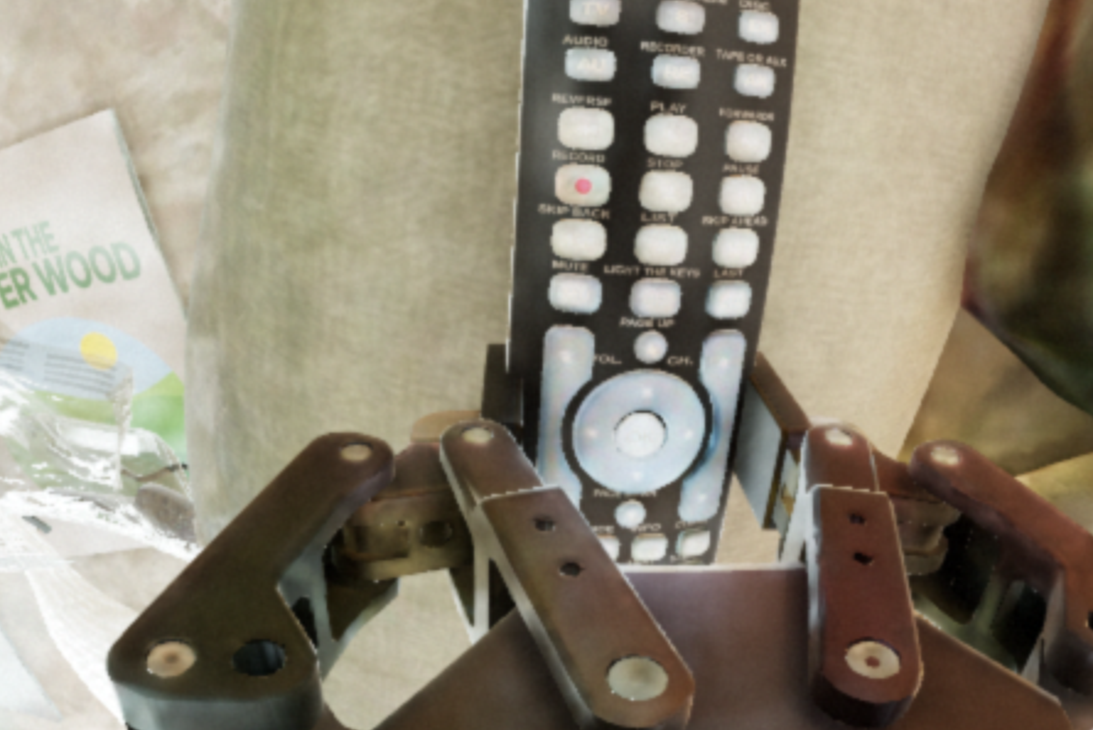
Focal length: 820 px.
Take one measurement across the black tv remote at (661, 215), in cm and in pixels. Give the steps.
Real span ≈ 4.9 cm
Opposite edges: (513, 208), (778, 222)
Span in pixels = √((778 − 513)² + (222 − 208)²) = 265 px
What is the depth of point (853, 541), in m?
0.10
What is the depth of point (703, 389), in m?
0.15
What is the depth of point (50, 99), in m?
0.30
